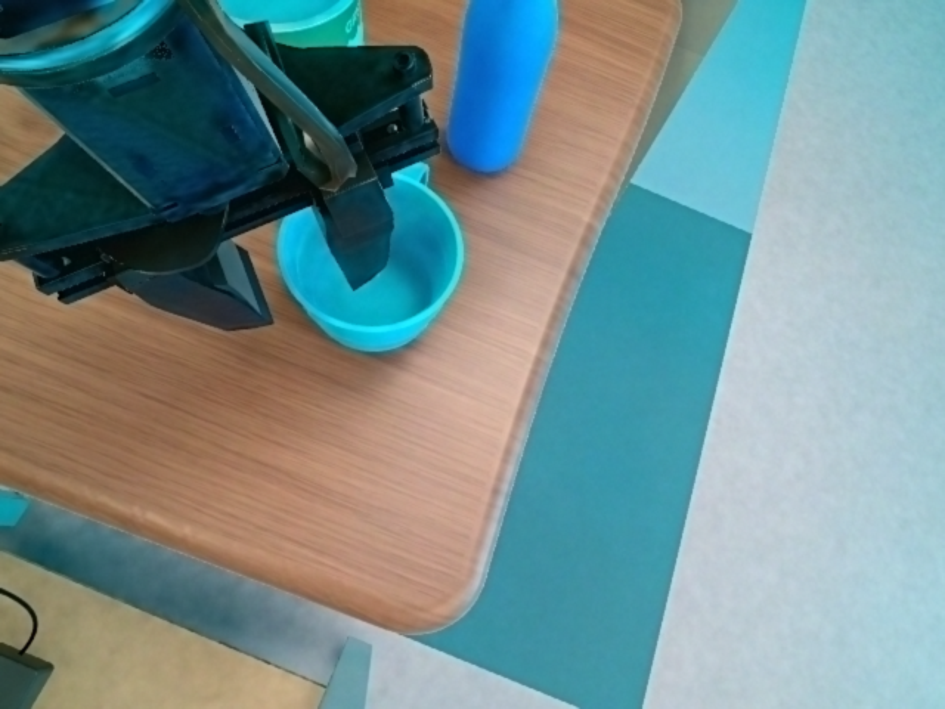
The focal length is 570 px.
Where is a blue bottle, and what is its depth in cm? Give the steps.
Location: (496, 74)
Edge pixels: (456, 76), (538, 89)
Apparent size = √((538 - 456)² + (89 - 76)²) = 83 px
True size ≈ 3.1 cm
Depth = focal length · true size / apparent size = 570 · 3.1 / 83 = 21.3 cm
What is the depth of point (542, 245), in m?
0.241
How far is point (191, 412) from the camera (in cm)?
19.8
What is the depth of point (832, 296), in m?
1.115
